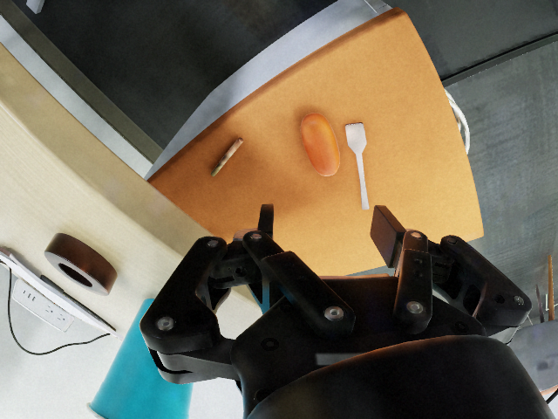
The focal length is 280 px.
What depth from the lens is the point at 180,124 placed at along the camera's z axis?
101.3 cm

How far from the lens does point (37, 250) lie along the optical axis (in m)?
0.233

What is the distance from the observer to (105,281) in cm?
18.2

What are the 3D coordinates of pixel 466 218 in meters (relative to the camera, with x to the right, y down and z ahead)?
(0.302, 0.015, 0.382)

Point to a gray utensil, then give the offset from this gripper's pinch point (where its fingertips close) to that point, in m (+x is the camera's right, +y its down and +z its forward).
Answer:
[358, 140], offset (0.069, -0.087, 0.149)

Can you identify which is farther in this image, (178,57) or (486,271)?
(178,57)

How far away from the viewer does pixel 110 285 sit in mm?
189

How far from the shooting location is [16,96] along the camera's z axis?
93 millimetres

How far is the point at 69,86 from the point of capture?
0.817 m

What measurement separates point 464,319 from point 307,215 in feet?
1.224

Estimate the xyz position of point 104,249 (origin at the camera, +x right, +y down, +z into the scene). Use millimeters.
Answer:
(-124, 28, 172)

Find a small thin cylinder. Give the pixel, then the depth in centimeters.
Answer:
(236, 147), 36.0 centimeters

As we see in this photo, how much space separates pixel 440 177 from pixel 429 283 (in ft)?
1.028

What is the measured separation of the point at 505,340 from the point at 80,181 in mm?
205

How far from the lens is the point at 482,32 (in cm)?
54.4

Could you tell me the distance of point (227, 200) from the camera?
0.455m

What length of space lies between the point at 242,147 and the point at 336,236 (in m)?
0.222

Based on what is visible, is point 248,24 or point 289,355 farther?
point 248,24

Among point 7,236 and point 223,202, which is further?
point 223,202
